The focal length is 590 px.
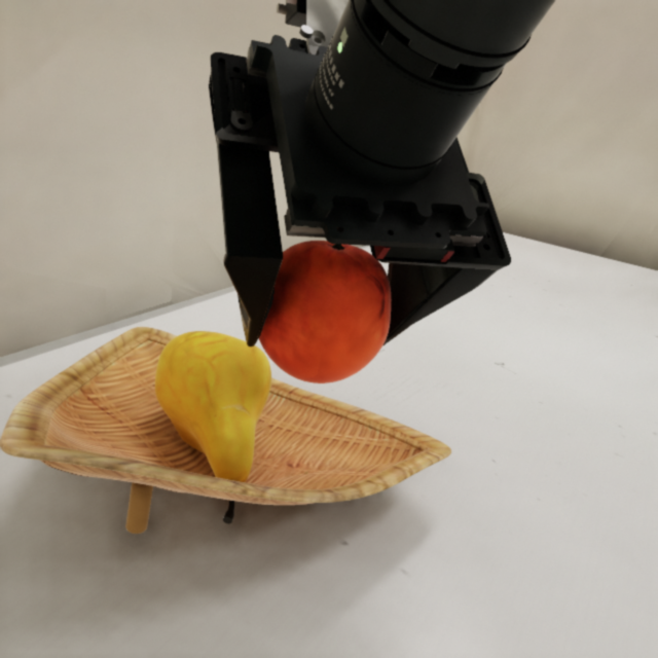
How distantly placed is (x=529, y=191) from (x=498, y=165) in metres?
0.080

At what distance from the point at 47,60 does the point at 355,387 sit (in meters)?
0.322

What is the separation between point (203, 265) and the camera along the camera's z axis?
0.612m

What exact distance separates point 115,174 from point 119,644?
366mm

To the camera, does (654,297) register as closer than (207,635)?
No

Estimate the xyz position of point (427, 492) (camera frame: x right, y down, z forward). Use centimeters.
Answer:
(5.9, 9.9, 35.6)

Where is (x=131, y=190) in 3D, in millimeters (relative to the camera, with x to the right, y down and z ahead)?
(-169, -118, 505)

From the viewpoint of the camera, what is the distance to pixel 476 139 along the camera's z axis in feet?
3.735

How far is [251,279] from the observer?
0.229 meters

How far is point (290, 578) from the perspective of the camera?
282mm

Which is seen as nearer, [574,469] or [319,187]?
[319,187]

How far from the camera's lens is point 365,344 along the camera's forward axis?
26.5 centimetres

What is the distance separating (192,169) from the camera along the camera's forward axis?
1.826 ft

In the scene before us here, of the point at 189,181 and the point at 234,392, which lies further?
the point at 189,181

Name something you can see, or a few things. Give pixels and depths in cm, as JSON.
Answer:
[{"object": "yellow pear", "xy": [213, 397], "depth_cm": 31.1}, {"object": "tan wicker bowl", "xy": [307, 438], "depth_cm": 36.6}]

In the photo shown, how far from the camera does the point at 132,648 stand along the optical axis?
238 mm

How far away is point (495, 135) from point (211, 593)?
3.429 ft

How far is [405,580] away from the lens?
0.291 meters
